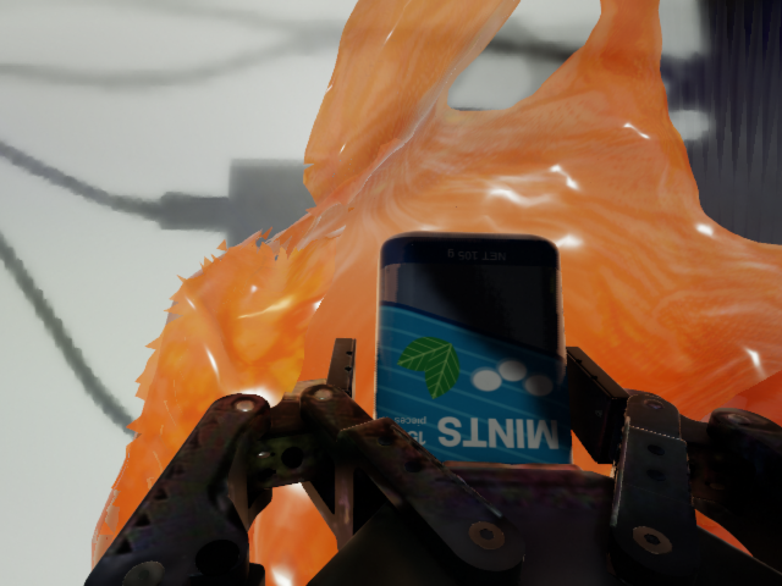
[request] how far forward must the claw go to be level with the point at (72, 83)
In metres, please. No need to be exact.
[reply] Roughly 0.06 metres.
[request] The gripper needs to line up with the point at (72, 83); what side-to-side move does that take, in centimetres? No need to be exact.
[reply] 16 centimetres to the left.
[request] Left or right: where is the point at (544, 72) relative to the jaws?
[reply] Right.
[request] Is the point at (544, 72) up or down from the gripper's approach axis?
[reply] Up.
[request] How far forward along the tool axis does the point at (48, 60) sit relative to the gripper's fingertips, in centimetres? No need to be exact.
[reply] Roughly 6 centimetres.
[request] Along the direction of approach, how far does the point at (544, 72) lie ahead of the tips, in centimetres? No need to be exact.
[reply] Roughly 7 centimetres.
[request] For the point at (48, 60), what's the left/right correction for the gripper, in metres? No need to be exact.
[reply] 0.17 metres to the left.
